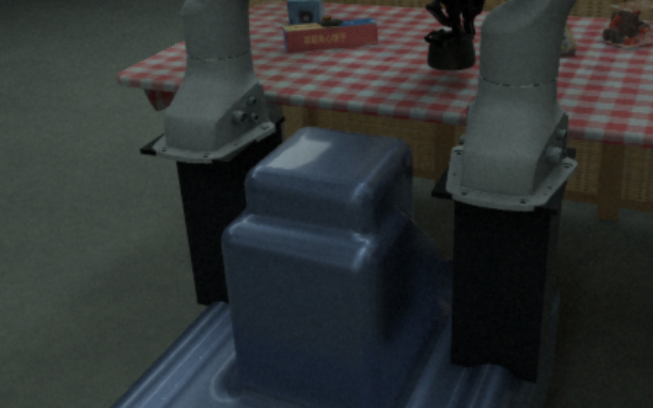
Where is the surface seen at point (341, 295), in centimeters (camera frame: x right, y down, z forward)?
(2.1, 12.5, 105.0)

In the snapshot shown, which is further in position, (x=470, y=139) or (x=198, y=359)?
(x=198, y=359)

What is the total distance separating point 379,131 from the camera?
2584 mm

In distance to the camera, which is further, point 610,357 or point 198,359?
point 610,357

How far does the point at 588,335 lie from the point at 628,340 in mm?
94

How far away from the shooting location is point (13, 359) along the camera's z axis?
192.4 centimetres

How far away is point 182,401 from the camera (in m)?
1.236

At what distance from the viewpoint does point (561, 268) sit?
215.8 centimetres

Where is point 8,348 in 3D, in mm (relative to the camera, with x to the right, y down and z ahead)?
(-829, 375, 1961)

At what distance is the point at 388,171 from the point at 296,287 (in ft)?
0.703

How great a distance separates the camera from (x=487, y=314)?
3.956 feet

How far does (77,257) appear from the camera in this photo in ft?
7.688

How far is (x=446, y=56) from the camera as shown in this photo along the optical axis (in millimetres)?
1410

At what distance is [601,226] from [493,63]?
4.844 ft

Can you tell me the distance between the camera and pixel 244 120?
1.236m

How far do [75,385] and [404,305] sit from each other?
101.1 centimetres

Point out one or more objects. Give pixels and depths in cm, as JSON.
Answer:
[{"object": "clear package", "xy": [623, 25], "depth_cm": 159.1}]
